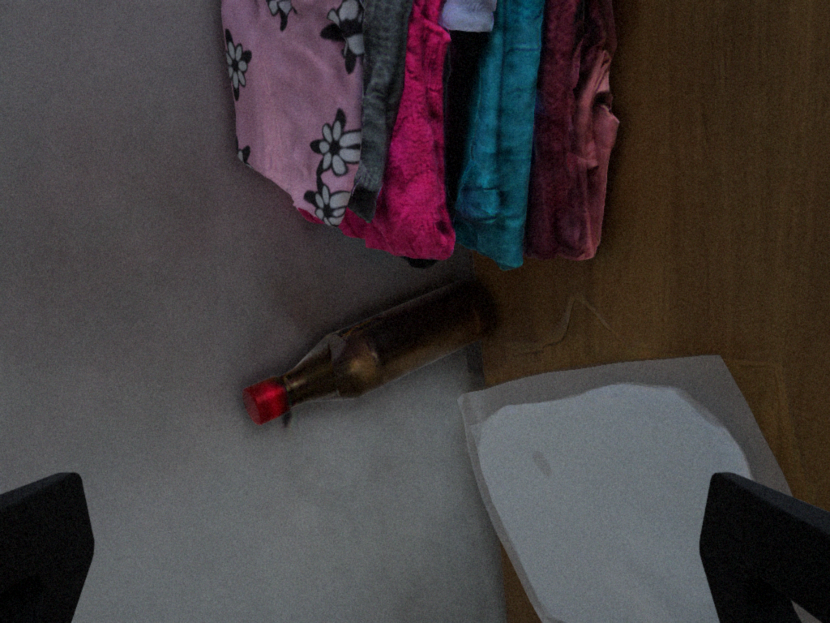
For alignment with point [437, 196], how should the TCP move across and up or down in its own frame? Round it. 0.02 m right and 0.04 m down
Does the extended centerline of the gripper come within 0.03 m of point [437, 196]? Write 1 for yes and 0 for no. 0
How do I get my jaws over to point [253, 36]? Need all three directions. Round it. 0.10 m left, 0.05 m up and 0.42 m forward
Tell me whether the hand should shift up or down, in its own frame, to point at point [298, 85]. up
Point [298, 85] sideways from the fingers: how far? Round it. 0.07 m left
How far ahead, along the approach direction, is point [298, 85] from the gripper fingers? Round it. 0.37 m
